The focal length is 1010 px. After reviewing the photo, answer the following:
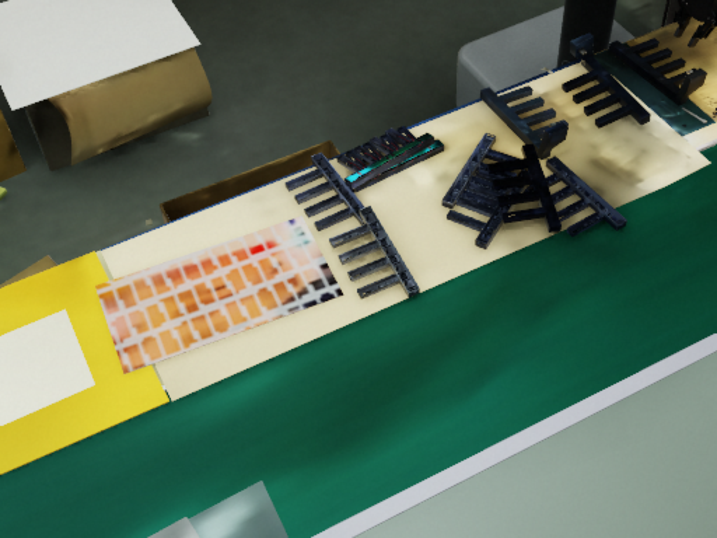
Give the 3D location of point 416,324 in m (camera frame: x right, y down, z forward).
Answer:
(0.100, 0.096, 1.750)

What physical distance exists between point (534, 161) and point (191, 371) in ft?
2.487

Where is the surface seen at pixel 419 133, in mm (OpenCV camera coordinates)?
(123, -273, 2045)

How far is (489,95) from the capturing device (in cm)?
207.3

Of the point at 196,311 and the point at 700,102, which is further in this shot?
the point at 700,102

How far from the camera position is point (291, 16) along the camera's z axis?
3.430 meters

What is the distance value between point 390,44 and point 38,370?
1944mm

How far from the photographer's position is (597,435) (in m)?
1.590

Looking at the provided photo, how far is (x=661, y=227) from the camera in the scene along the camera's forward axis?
6.112 feet

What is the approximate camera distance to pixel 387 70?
3.225 m

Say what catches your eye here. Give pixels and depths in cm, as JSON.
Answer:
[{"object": "dark comb-shaped rack", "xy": [339, 187], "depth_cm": 194.3}]

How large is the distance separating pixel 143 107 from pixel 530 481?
179.4 cm

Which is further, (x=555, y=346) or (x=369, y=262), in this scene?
(x=369, y=262)

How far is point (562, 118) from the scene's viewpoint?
2053mm

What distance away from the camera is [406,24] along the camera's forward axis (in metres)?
3.371

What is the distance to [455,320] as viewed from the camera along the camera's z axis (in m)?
1.752

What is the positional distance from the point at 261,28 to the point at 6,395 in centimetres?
200.4

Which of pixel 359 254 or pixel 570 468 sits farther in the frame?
pixel 359 254
